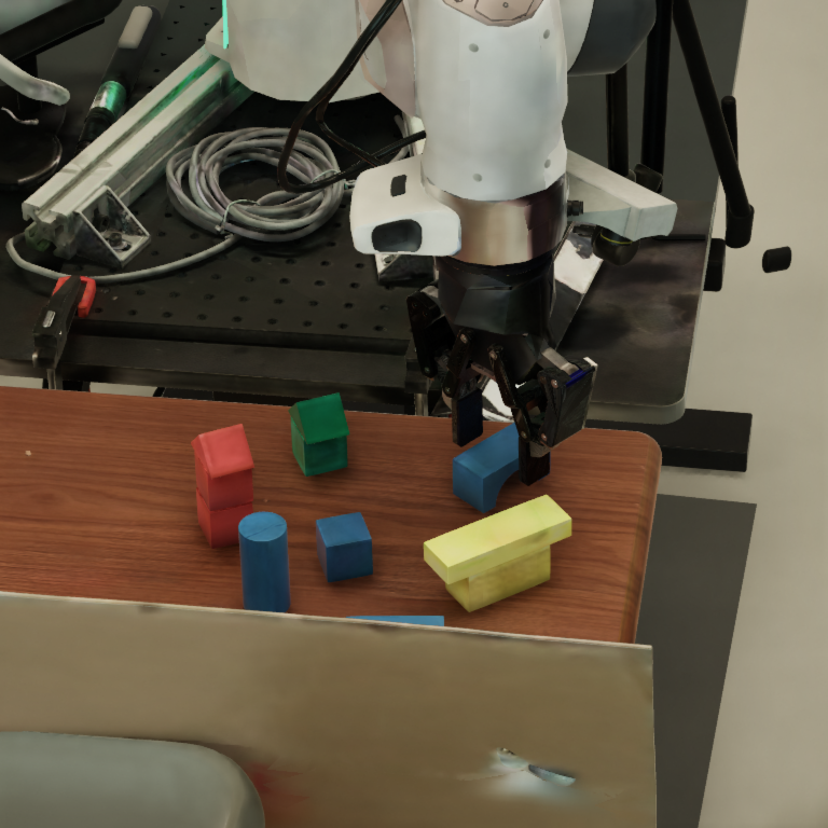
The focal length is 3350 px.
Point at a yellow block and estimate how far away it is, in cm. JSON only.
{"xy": [500, 542], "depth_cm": 204.5}
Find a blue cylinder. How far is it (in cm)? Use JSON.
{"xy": [272, 569], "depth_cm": 203.7}
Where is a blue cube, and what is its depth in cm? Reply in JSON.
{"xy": [332, 537], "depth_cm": 207.6}
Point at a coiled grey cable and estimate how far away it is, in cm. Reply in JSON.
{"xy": [237, 151], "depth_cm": 253.5}
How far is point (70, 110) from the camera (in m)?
2.63
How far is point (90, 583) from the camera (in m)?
2.09
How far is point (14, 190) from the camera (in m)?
2.54
